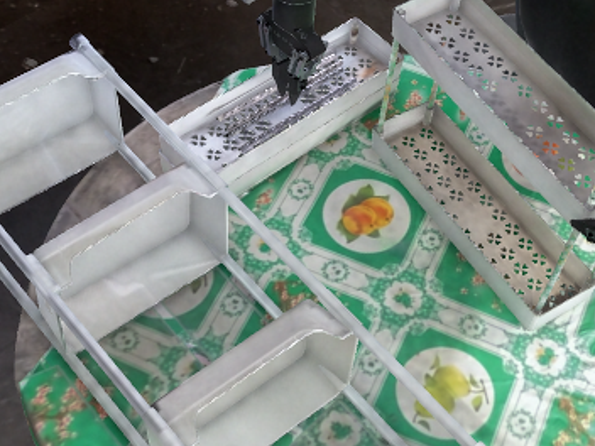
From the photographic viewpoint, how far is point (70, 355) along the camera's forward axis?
44.10 inches

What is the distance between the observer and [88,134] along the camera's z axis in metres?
1.31

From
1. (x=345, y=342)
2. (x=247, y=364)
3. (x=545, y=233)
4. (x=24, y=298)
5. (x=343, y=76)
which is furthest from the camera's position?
(x=343, y=76)

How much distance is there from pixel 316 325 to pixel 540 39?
0.72 metres

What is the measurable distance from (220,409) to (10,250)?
28.1cm

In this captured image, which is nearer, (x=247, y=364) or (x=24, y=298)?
(x=247, y=364)

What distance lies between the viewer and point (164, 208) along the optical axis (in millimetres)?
1175

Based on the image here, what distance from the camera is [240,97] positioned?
1314 mm

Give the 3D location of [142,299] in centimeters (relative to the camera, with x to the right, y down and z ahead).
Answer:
(-18.3, 9.1, 117.6)

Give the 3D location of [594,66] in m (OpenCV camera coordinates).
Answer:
(0.446, -0.235, 1.517)

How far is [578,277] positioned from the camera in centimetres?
121.9

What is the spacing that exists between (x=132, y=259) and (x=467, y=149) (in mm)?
460

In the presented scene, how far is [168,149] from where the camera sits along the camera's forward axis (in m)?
1.25

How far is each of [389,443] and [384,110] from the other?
0.43 m

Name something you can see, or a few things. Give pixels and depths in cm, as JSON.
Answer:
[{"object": "large perforated tray", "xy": [534, 76], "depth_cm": 113.4}]

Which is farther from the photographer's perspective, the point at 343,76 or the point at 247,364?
the point at 343,76

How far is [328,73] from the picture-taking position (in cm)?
136.5

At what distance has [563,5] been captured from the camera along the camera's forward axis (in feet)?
4.58
